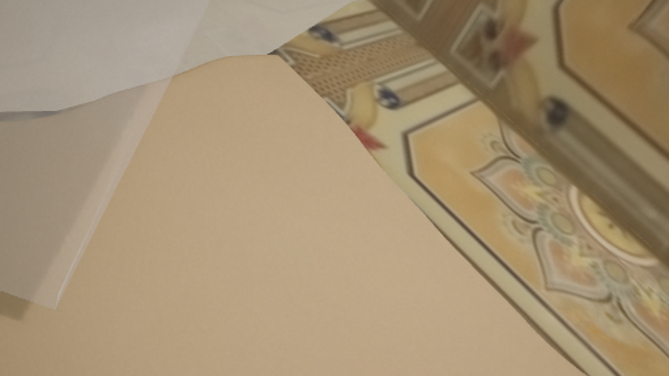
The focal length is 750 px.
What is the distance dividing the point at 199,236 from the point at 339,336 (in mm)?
77

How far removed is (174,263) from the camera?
1.049 ft

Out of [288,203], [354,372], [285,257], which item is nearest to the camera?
[354,372]

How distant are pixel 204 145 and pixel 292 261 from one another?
78 millimetres

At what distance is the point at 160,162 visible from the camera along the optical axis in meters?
0.356

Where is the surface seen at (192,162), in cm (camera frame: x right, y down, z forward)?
(-6.9, -1.2, 36.5)

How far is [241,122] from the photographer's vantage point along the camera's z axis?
0.401 meters

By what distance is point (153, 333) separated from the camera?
29.2 centimetres

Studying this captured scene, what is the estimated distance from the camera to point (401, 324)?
35.0cm

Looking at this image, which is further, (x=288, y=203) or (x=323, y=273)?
(x=288, y=203)

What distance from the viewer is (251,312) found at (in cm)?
31.9

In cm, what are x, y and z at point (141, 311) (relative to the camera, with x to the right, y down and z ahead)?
(-7.7, 4.9, 29.7)

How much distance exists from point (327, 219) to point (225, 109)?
3.34 inches

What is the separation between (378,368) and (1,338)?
6.01 inches

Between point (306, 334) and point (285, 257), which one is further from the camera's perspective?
point (285, 257)

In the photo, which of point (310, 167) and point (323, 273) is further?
point (310, 167)

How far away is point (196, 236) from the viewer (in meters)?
0.335

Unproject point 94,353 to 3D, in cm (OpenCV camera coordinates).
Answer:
(-8.9, 6.1, 27.7)

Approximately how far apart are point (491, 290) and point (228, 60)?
198mm

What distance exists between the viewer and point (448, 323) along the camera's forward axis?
1.194ft

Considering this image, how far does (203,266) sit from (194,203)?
37 millimetres

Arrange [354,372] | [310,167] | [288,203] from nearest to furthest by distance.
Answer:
1. [354,372]
2. [288,203]
3. [310,167]

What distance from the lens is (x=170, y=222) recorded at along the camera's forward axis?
334 millimetres
